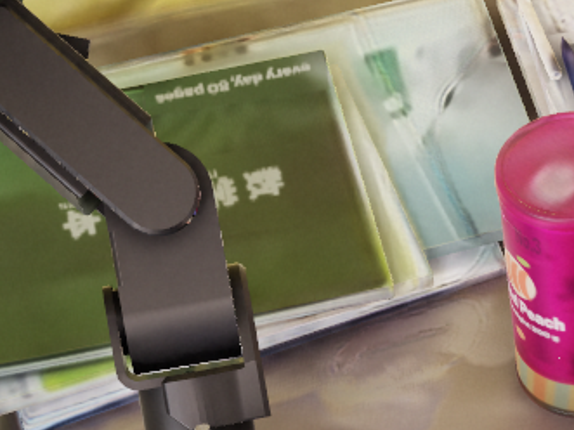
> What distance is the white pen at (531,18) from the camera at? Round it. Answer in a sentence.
In camera coordinates, the white pen at (531,18) has a depth of 2.5 meters.
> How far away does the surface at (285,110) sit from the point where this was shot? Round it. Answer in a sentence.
In this image, the depth of the surface at (285,110) is roughly 2.5 meters.
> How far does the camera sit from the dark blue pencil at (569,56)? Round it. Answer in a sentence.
In camera coordinates, the dark blue pencil at (569,56) has a depth of 2.5 meters.
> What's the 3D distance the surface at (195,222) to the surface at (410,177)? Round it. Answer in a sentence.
The straight-line distance between the surface at (195,222) and the surface at (410,177) is 0.3 meters.
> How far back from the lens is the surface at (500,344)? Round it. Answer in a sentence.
The surface at (500,344) is at a depth of 2.4 meters.
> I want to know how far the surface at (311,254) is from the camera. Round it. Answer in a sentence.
The surface at (311,254) sits 2.4 meters from the camera.
